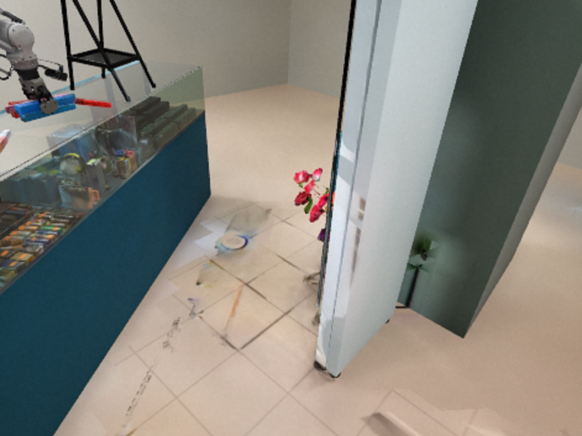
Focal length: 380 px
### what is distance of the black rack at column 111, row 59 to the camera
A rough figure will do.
I'd estimate 1.8 metres.

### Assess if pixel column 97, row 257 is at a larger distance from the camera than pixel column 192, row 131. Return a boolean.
false

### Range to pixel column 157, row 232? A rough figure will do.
Depth: 2.0 metres.

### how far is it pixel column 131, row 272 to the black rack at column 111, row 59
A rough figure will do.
Estimated: 1.0 metres.

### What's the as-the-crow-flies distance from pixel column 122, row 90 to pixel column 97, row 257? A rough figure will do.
~0.7 metres

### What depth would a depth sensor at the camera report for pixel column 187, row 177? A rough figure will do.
2.4 metres or so.

